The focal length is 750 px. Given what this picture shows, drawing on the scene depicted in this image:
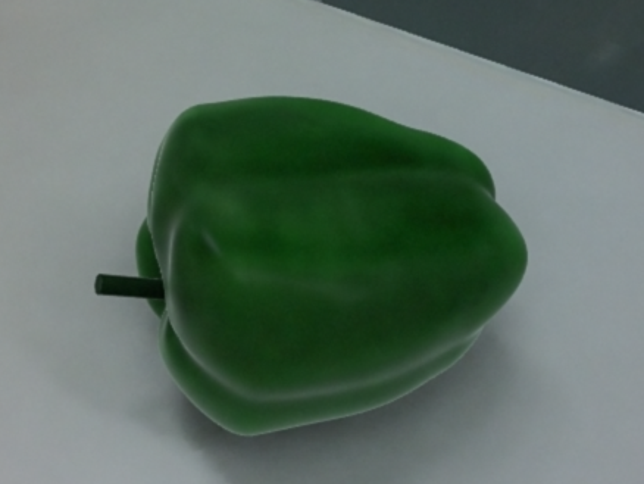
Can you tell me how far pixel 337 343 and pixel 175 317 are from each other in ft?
0.110

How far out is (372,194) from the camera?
162mm

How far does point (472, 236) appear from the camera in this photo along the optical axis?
0.538 feet

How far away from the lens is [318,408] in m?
0.164

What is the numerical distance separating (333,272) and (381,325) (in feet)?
0.048

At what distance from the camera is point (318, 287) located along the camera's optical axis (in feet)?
0.470

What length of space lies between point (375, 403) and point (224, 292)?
0.053 meters

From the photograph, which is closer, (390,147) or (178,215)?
(178,215)

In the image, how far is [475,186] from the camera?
0.179 meters

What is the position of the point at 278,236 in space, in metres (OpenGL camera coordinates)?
(-0.008, 0.001, -0.146)

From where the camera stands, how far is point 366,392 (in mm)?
164

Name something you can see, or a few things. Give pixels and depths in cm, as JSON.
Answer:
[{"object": "green pepper", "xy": [324, 314], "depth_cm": 14.3}]

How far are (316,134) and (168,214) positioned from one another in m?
0.039

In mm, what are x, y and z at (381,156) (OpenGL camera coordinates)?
(14, 20, -174)

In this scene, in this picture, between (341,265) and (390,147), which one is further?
(390,147)

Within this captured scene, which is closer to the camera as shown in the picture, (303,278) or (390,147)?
(303,278)

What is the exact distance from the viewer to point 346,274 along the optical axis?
0.146 metres

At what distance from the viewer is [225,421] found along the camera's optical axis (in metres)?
0.167
